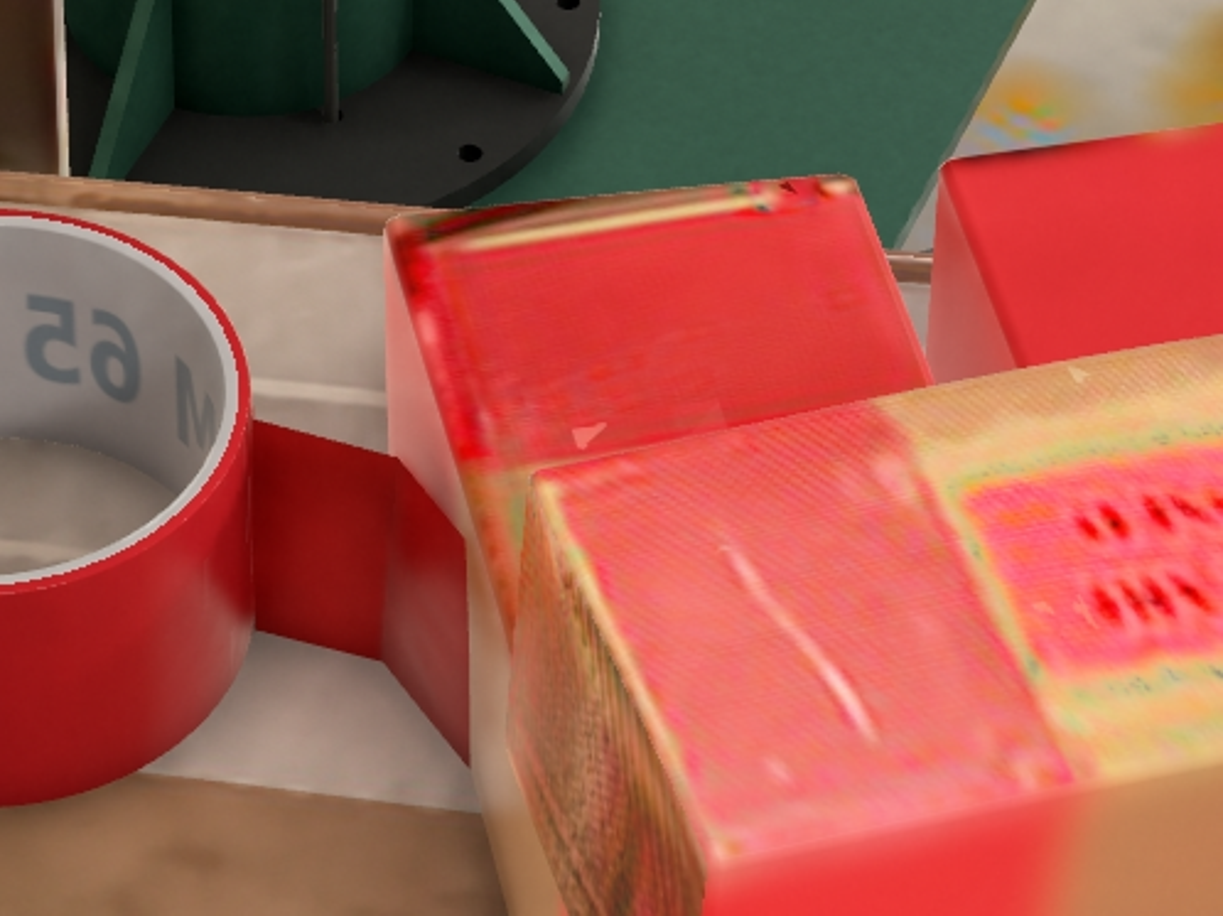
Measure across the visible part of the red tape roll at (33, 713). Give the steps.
Physical span ≈ 9.8 cm
Opposite edges: (64, 216), (109, 783)
Span in pixels = √((109 - 64)² + (783 - 216)²) = 569 px
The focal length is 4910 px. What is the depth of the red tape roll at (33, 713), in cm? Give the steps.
Depth = focal length × physical span / span in pixels = 4910 × 9.8 / 569 = 84.6 cm
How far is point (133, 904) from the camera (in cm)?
80.5
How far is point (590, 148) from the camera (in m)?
1.699
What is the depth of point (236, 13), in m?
1.659
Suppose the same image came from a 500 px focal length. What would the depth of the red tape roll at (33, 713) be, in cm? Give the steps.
Depth = focal length × physical span / span in pixels = 500 × 9.8 / 569 = 8.6 cm
